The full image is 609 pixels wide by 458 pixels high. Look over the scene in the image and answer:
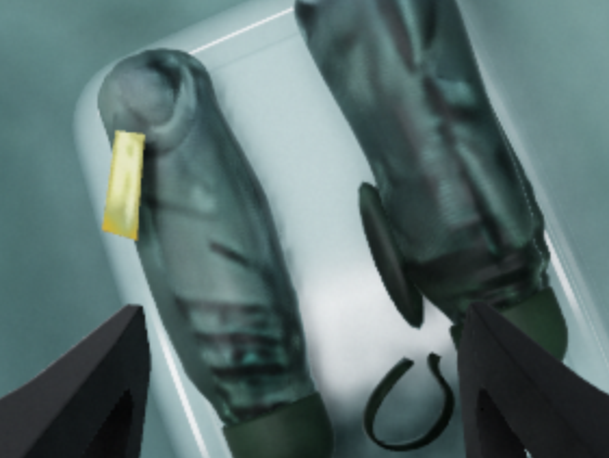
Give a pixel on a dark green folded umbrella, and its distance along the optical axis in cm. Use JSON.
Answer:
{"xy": [382, 81], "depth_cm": 23.3}

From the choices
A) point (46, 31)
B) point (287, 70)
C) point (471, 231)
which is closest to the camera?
point (471, 231)

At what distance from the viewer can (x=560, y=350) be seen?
0.738 ft

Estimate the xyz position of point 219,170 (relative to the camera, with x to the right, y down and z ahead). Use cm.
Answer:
(-3.1, -2.1, 24.7)

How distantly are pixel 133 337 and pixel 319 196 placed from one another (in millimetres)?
177

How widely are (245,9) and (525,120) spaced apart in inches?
5.09

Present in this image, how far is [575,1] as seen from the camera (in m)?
0.166

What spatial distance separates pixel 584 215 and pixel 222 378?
0.454ft

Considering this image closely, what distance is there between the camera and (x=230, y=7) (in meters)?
0.285

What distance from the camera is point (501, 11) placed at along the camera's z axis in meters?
0.226

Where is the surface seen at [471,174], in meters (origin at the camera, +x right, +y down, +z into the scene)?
(0.056, -0.017, 0.226)

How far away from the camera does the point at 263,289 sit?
0.784ft

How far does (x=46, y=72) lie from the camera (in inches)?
10.46

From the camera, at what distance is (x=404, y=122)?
0.757ft

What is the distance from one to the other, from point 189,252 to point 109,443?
0.451 feet

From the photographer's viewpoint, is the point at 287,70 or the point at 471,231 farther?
the point at 287,70

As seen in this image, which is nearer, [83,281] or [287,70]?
[83,281]

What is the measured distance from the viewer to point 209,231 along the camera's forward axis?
0.239m
